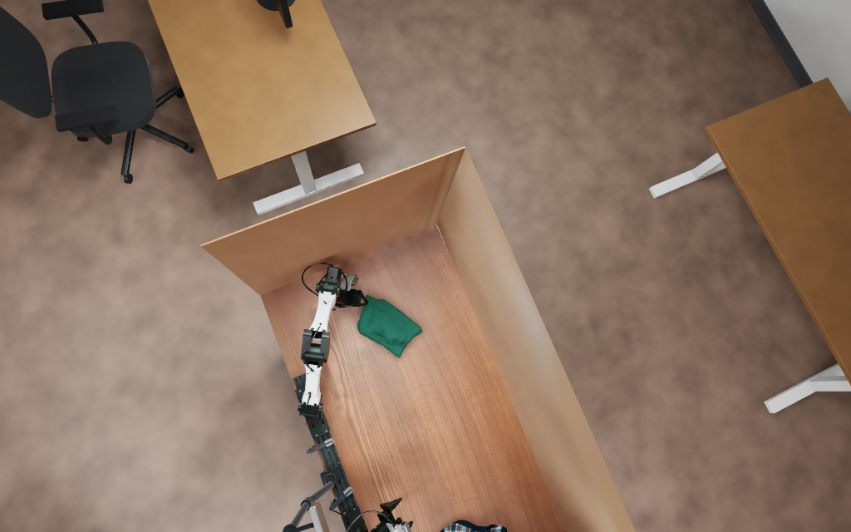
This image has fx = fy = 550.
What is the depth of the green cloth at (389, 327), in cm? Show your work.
Actual span ≈ 23.7 cm
Edge pixels: (362, 310), (410, 340)
Apparent span = √((410 − 362)² + (340 − 310)²) = 57 px
Depth = focal length × actual span ÷ apparent span = 550 × 23.7 ÷ 57 = 228.7 cm
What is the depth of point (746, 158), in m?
2.656
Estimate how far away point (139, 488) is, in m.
2.768
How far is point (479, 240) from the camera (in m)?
1.883
